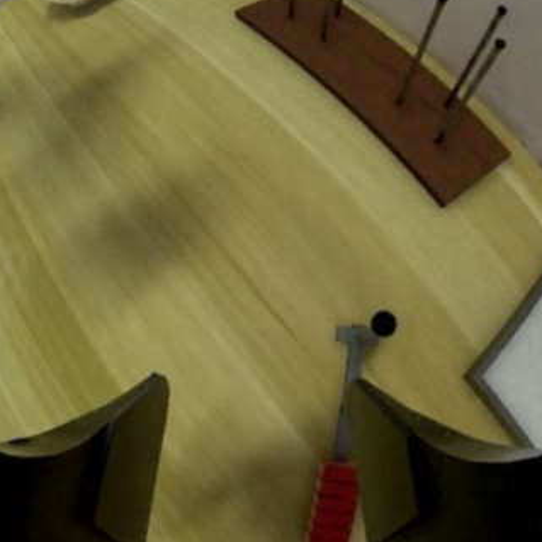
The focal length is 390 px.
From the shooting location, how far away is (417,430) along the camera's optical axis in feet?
0.279

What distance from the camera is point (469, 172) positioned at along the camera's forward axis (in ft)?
0.927

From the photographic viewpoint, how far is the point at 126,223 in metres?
0.281

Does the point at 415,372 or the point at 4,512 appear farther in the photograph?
the point at 415,372

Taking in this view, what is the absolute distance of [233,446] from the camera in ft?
0.776

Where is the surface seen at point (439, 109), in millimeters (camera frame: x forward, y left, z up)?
(300, -146, 146)

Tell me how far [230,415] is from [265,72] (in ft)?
0.948

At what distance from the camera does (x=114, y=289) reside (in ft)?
0.874

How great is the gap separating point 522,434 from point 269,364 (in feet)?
0.639

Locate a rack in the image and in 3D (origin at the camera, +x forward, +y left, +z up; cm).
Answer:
[308, 24], at (32.8, -3.8, 24.4)

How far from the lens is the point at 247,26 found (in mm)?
341

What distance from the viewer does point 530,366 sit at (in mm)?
242

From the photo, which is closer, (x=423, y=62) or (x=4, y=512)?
(x=4, y=512)

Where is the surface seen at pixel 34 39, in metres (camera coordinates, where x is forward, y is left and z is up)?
(0.354, 0.278, 0.295)

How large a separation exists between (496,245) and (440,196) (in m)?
0.063

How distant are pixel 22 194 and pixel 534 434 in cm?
46.7

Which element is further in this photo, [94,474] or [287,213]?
[287,213]

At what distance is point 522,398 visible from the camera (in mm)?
235
